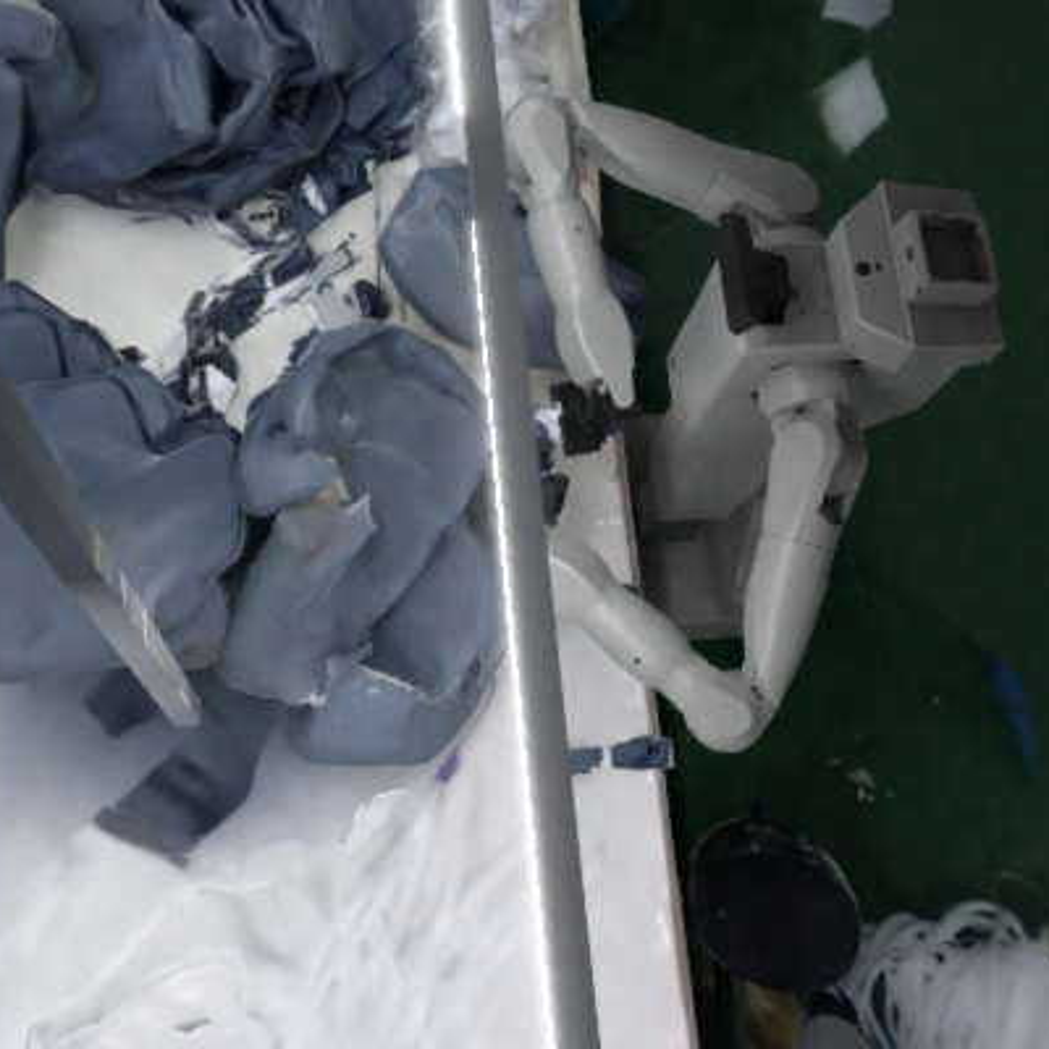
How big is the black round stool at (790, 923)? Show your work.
Physical size ~ 37.2 cm
Opposite edges: (702, 836), (844, 977)
Apparent size = sqrt((844 - 702)**2 + (977 - 836)**2) = 200 px
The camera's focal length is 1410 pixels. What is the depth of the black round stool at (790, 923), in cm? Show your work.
Depth = focal length * physical size / apparent size = 1410 * 37.2 / 200 = 262.3 cm
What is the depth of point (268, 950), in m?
2.438
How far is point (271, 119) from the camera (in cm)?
277.5
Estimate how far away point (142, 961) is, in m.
2.422
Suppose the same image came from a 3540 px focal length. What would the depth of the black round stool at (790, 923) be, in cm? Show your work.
Depth = focal length * physical size / apparent size = 3540 * 37.2 / 200 = 658.4 cm
